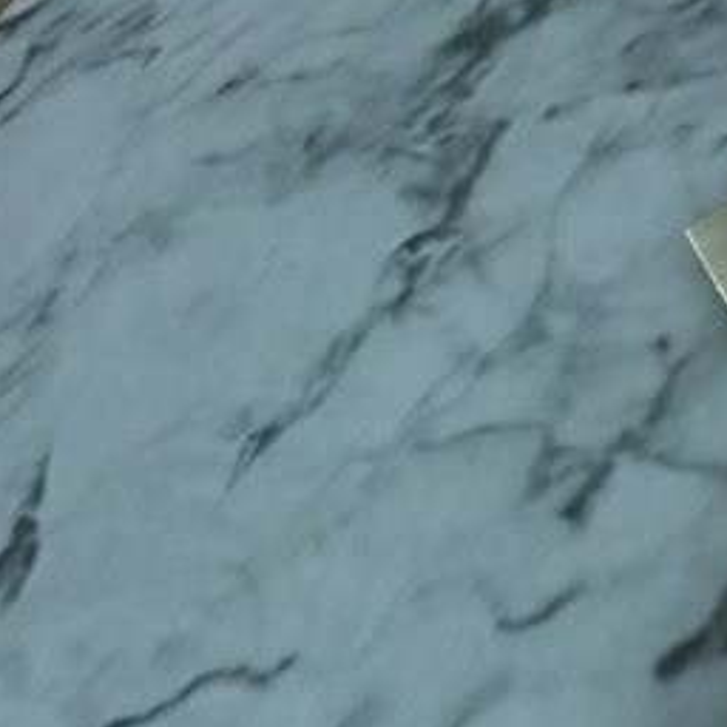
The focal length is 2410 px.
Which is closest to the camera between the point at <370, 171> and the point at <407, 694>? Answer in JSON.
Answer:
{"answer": "point at <407, 694>"}
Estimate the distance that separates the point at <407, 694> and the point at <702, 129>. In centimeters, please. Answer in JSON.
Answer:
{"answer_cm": 14.0}
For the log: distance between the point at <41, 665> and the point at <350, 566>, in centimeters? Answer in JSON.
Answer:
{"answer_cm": 7.4}
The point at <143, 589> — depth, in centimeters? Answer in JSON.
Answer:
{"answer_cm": 51.0}
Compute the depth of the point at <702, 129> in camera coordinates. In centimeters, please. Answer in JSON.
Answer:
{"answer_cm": 51.2}
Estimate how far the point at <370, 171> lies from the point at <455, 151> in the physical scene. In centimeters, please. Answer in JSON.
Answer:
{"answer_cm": 2.2}
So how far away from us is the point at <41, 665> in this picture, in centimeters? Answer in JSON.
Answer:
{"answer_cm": 51.1}
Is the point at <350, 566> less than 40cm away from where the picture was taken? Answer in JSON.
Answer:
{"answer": false}
